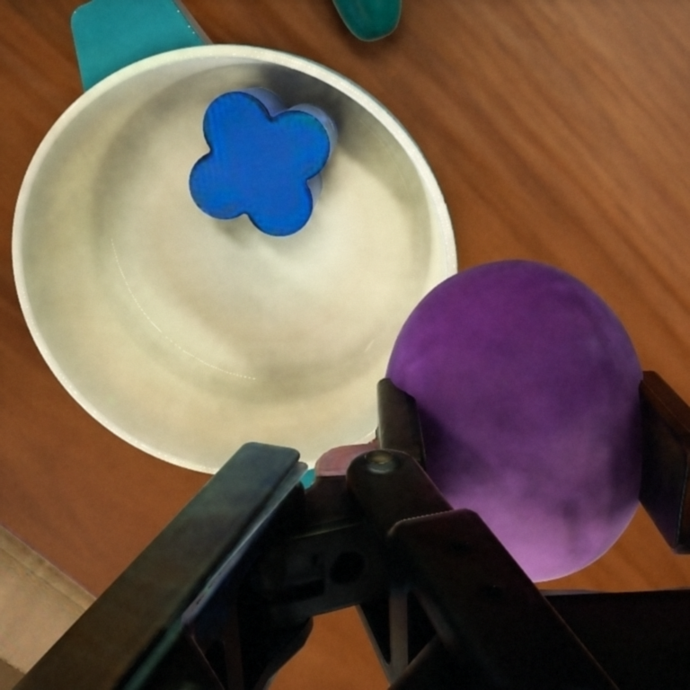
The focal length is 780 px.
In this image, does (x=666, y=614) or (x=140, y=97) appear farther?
(x=140, y=97)

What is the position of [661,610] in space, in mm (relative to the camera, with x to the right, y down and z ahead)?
(37, 31, 92)

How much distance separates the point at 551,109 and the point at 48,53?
0.545ft

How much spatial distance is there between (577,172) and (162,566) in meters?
0.212

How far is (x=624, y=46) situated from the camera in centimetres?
24.6

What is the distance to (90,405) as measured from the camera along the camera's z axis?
9.13 inches

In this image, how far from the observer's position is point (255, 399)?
283 millimetres

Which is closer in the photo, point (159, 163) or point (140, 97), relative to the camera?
point (140, 97)

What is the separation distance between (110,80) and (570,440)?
14.4 centimetres

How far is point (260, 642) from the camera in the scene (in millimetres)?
119

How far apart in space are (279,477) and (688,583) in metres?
0.260

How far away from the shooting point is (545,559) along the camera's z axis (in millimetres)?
150

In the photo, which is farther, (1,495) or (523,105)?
(1,495)

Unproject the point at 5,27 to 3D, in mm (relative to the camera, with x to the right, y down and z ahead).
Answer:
(-111, -104, 253)

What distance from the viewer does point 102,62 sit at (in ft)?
0.668

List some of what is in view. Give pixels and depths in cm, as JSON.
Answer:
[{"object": "blue flower-shaped block", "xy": [254, 181], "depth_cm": 22.5}]

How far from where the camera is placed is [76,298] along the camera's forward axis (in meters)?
0.251

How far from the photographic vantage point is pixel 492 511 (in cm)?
14.5
